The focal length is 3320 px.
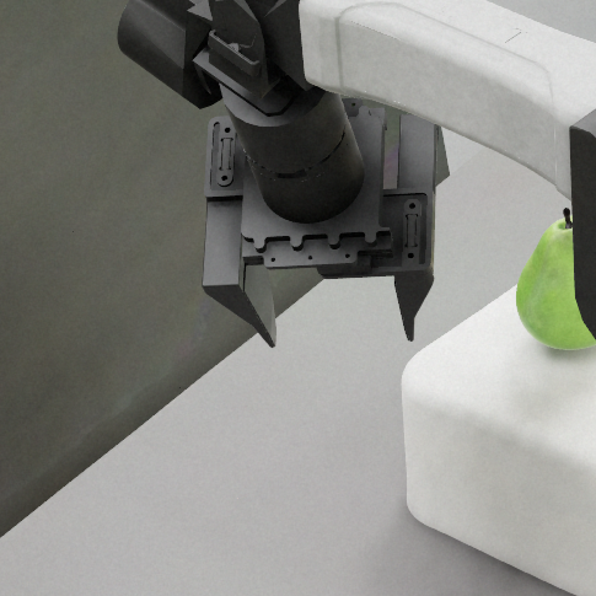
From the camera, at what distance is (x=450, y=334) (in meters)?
2.020

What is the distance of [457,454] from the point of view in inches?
77.43

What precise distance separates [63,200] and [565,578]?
0.585m

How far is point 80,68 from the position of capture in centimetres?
234.8

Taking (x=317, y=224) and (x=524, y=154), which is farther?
(x=317, y=224)

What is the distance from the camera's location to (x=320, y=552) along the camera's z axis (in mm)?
2017

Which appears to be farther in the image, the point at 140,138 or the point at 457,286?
the point at 140,138

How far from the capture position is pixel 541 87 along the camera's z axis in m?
1.517

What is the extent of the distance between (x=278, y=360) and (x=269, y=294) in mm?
379

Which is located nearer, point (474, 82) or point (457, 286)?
point (474, 82)

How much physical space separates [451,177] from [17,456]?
1.213ft

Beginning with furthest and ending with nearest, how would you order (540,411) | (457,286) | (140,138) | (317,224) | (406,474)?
(140,138), (457,286), (406,474), (540,411), (317,224)

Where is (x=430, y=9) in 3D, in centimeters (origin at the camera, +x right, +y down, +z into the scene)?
(6.3, -13.7, 157.3)

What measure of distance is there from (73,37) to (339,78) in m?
0.754

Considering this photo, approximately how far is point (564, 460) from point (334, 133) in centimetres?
29.3

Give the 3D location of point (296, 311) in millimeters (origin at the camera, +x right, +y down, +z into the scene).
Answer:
(-1, 9, 2262)

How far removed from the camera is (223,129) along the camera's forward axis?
1.815 m

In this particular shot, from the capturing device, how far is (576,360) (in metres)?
1.970

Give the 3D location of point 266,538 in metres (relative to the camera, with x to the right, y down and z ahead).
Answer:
(-0.020, 0.148, 2.039)

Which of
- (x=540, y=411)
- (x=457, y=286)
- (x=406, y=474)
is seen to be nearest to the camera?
(x=540, y=411)

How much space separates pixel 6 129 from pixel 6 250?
8.7 cm

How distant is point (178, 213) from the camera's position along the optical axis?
8.086 ft

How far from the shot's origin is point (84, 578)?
6.688 ft
